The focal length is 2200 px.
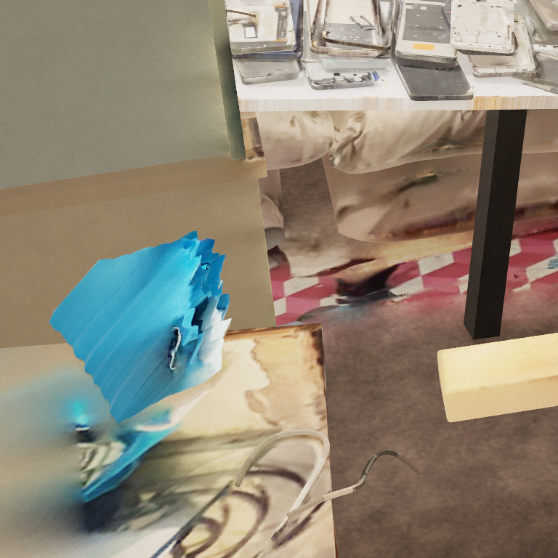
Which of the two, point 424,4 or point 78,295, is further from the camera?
point 424,4

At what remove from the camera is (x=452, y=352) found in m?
2.100

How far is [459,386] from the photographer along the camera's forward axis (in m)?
2.056

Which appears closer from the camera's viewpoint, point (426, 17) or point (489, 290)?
point (426, 17)

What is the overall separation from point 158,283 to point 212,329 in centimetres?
6.9

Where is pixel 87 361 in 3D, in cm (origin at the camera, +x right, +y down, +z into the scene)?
(-18.0, 7.7, 206.9)

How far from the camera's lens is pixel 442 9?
256.7 centimetres

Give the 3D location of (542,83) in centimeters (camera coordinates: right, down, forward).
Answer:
(29.5, -21.9, 246.8)

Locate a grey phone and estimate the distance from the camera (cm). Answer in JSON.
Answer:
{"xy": [253, 71], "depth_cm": 244.9}

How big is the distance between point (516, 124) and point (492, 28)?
1.866 feet

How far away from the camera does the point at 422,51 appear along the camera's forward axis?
248.6 centimetres

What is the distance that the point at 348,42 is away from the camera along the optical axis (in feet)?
8.132

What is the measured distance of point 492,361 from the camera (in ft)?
6.829

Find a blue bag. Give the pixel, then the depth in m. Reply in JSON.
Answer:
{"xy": [127, 319], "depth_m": 2.070}

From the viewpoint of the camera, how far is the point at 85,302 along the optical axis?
2122 millimetres

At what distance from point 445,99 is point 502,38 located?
0.123 meters

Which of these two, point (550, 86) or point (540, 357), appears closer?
point (540, 357)

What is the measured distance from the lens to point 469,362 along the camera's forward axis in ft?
6.838

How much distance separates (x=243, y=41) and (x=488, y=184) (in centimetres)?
74.5

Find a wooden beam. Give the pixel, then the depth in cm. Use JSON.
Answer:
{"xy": [525, 368], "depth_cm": 206.7}
